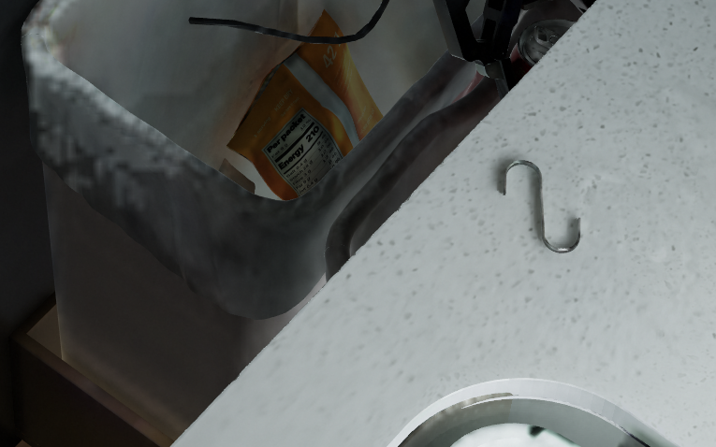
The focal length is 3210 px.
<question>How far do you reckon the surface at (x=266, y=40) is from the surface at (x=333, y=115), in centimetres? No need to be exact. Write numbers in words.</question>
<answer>Eight centimetres.</answer>
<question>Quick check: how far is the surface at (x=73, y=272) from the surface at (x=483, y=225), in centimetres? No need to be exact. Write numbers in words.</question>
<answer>Sixty-two centimetres.</answer>
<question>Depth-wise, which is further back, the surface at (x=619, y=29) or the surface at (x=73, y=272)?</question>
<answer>The surface at (x=73, y=272).</answer>
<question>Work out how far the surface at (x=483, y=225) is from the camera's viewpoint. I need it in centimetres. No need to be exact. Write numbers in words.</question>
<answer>Two hundred centimetres.</answer>
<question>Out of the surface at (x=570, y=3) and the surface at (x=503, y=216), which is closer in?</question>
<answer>The surface at (x=503, y=216).</answer>
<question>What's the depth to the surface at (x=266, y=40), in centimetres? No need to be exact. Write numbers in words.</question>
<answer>Two hundred sixty-one centimetres.</answer>
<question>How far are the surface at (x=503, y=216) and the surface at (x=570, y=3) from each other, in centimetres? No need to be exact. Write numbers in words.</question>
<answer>Forty centimetres.</answer>
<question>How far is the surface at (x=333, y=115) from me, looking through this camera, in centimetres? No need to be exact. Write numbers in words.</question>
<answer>Two hundred sixty-two centimetres.</answer>
